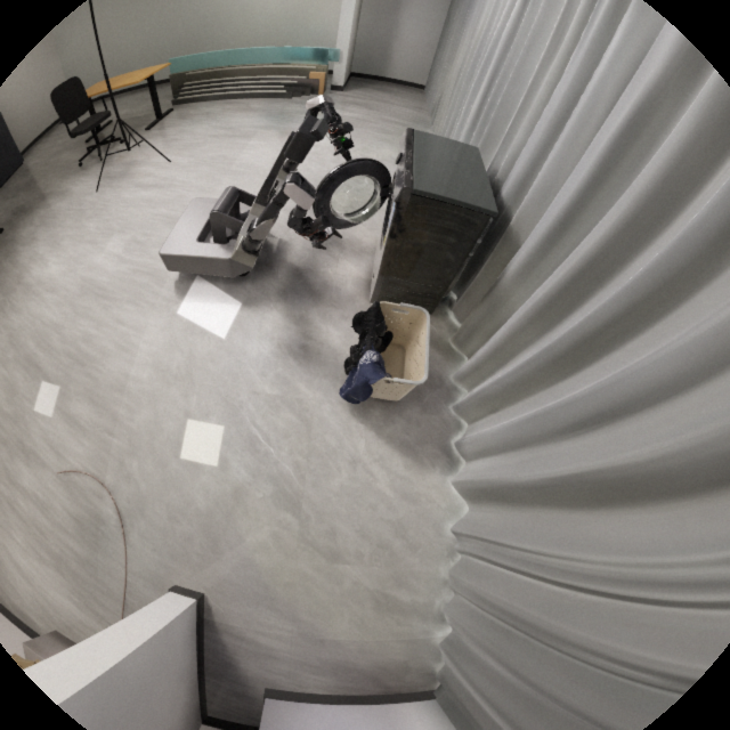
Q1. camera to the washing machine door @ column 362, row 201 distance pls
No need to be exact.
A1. 5 feet

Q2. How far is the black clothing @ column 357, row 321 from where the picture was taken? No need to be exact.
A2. 5 feet

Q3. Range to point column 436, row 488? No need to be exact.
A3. 5 feet

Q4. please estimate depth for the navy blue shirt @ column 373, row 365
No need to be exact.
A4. 4 feet

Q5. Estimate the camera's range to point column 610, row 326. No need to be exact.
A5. 2 feet

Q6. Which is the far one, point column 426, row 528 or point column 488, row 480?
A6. point column 426, row 528

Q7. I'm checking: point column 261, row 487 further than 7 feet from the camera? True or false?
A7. false

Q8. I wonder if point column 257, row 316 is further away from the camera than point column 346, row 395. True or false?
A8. true

